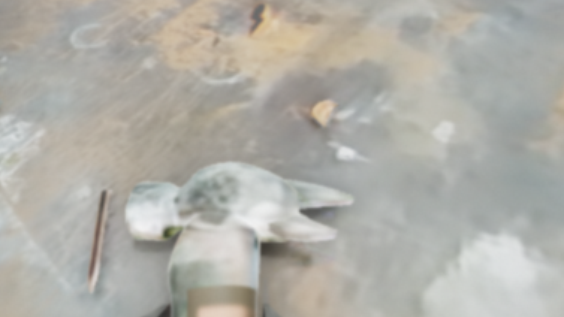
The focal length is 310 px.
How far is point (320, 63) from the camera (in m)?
0.200
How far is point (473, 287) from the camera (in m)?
0.131
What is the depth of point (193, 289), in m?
0.095
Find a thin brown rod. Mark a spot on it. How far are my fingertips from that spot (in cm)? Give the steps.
Where the fingertips would meet: at (215, 307), depth: about 11.0 cm
Thin brown rod: at (92, 272), depth: about 13.0 cm
Forward = object depth - fingertip depth = 13.0 - 11.0 = 2.0 cm
Right of the fingertips: about -5.4 cm
Down from the fingertips: about -0.4 cm
Total distance = sqrt(forward^2 + right^2 + down^2) = sqrt(2.0^2 + (-5.4)^2 + (-0.4)^2) = 5.8 cm
